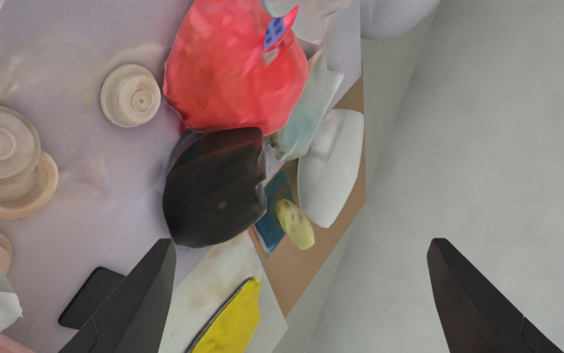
**Question:** Taking depth into account, what's the distance between the black pouch at (x=220, y=160) and the red plastic bag at (x=225, y=71)? Report lengths in m.
**Answer:** 0.115 m

**Question:** How far do you reckon the spot at pixel (x=372, y=3) is from the yellow cloth at (x=229, y=328)? Report lengths in m.
**Answer:** 0.927 m

**Question:** Guess how far the yellow cloth at (x=229, y=328) is from the lens. Report lengths in m.
**Answer:** 0.866 m

**Question:** how far away is the red plastic bag at (x=225, y=71) from the camera in this shot
Report lengths in m.
**Answer:** 0.508 m

**Question:** Which one is closer to the lens, the black pouch at (x=220, y=160) or the spot at pixel (x=372, y=3), in this image?
**Answer:** The black pouch at (x=220, y=160)

